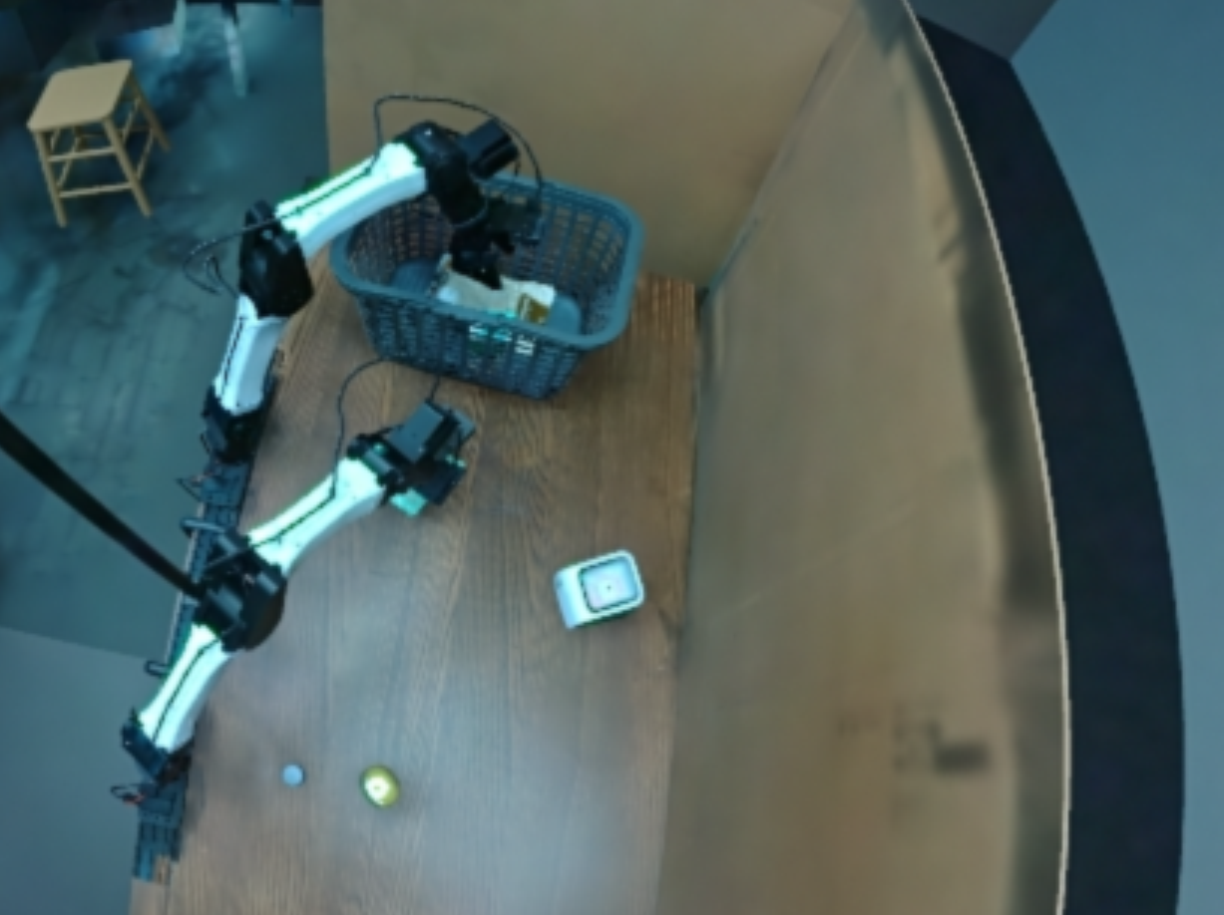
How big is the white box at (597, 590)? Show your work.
Physical span ≈ 12.6 cm
Edge pixels: (560, 601), (639, 579)
Span in pixels = √((639 − 560)² + (601 − 579)²) = 82 px
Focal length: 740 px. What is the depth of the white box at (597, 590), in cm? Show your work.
Distance = focal length × physical span / span in pixels = 740 × 12.6 / 82 = 113.7 cm
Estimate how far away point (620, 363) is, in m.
1.323
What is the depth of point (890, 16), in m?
0.635
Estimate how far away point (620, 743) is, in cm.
112.5
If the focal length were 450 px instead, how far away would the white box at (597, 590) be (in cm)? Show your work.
Distance = focal length × physical span / span in pixels = 450 × 12.6 / 82 = 69.1 cm
